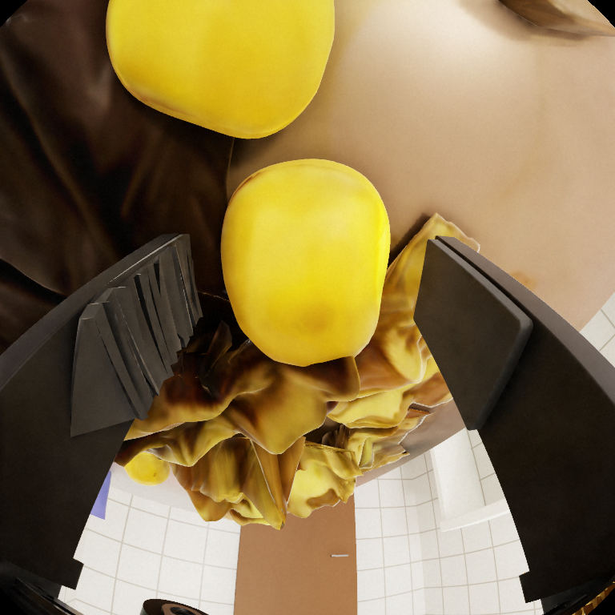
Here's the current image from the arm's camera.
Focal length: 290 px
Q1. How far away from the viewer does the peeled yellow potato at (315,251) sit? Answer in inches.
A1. The peeled yellow potato at (315,251) sits about 2.7 inches away.

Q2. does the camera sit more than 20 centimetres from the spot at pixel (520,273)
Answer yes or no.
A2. no

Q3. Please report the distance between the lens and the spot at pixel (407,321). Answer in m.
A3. It's about 0.108 metres away.

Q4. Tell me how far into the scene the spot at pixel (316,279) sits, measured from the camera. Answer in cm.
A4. The camera is 7.1 centimetres from the spot at pixel (316,279).

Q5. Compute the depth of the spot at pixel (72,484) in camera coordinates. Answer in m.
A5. Around 0.029 metres.

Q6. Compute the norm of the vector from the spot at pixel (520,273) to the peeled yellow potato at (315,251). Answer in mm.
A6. 113 millimetres

